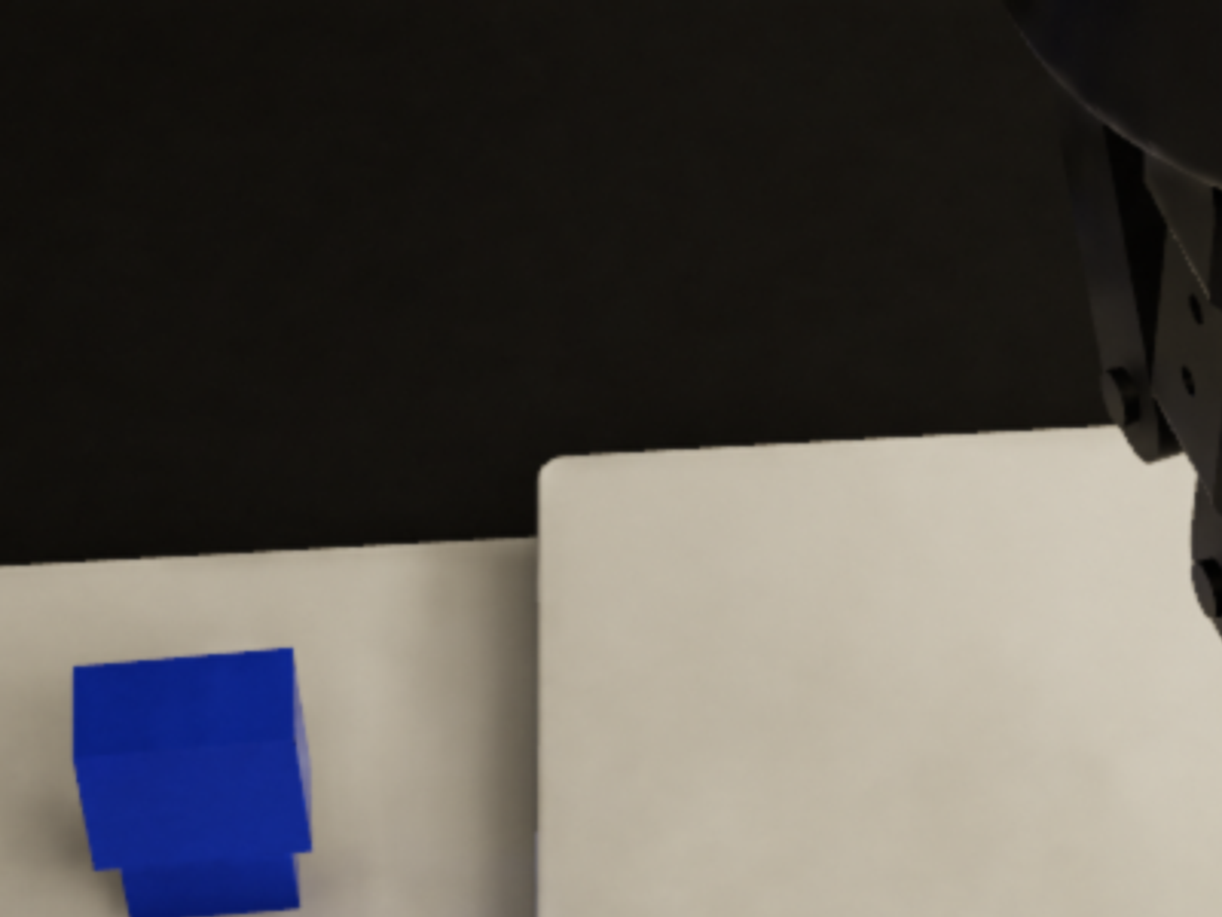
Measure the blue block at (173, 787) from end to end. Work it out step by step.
Actual size ≈ 2.2 cm
Edges: (79, 796), (310, 776)
Apparent size = √((310 − 79)² + (796 − 776)²) = 232 px
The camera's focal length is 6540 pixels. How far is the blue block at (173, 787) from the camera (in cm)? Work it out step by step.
Distance = focal length × actual size / apparent size = 6540 × 2.2 / 232 = 62.0 cm
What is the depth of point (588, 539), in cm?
65.0
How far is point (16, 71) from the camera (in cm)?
73.6
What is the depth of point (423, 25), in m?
0.74
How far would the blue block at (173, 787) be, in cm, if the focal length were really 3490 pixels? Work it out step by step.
Distance = focal length × actual size / apparent size = 3490 × 2.2 / 232 = 33.1 cm
